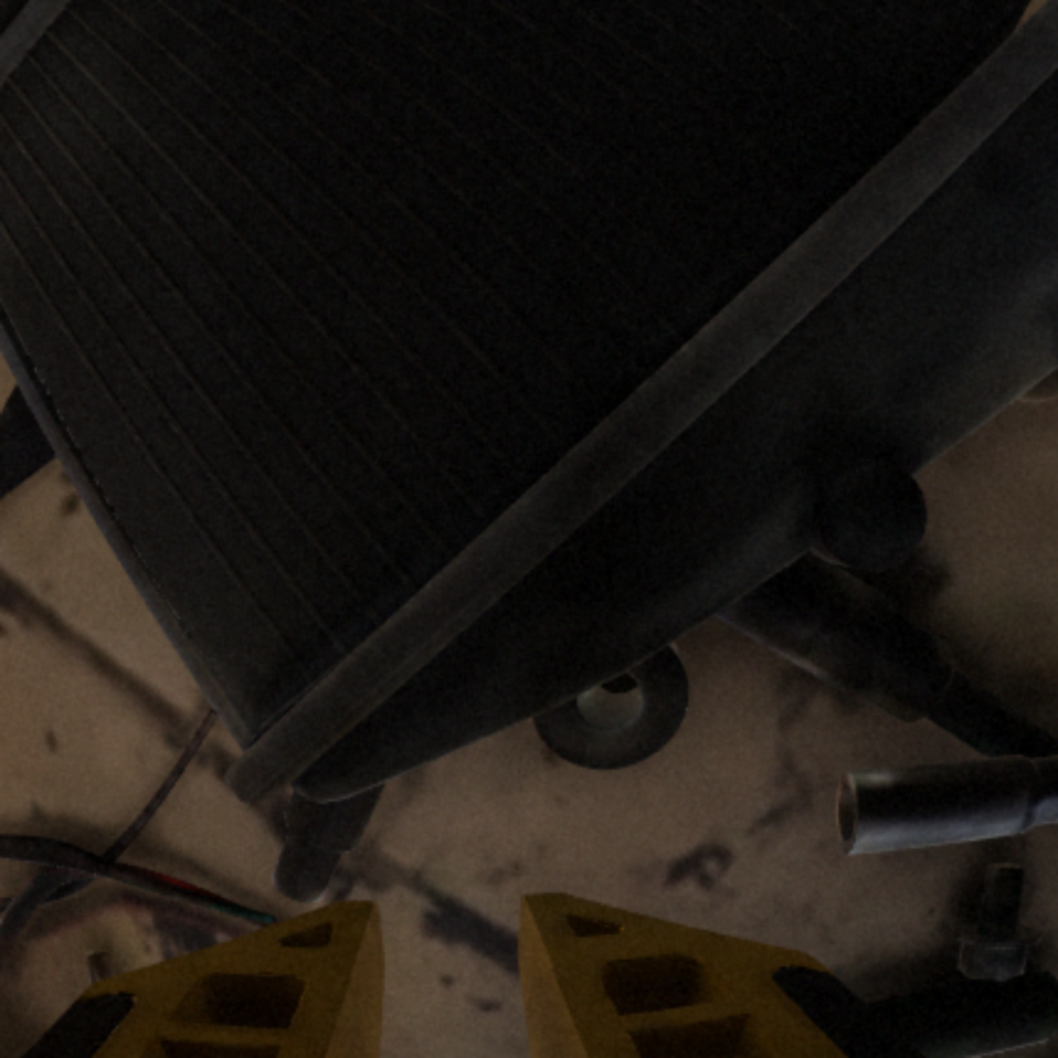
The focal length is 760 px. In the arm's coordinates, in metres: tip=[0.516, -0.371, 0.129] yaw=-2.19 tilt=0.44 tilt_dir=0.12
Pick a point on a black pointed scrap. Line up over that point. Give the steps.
Black pointed scrap: pixel (8, 450)
Going straight down, the gripper lands at: (519, 814)
Gap right in the image ≈ -0.121 m
Gap up in the image ≈ 0.077 m
Image right, in the arm's axes = (cos(yaw), sin(yaw)) = (cos(-2.19), sin(-2.19)) = (-0.580, -0.814)
Image up, in the arm's axes = (-sin(yaw), cos(yaw)) = (0.814, -0.580)
Move = gap right × image right + gap up × image up = -0.121 × (-0.580, -0.814) + 0.077 × (0.814, -0.580) = (0.133, 0.054) m
Goal = tip + move = (0.516, -0.371) + (0.133, 0.054) = (0.649, -0.317) m
Distance to move = √(0.133² + 0.054²) = 0.144 m
Already lined up (within 0.02 m)? 0.144 ≥ 0.02, so no
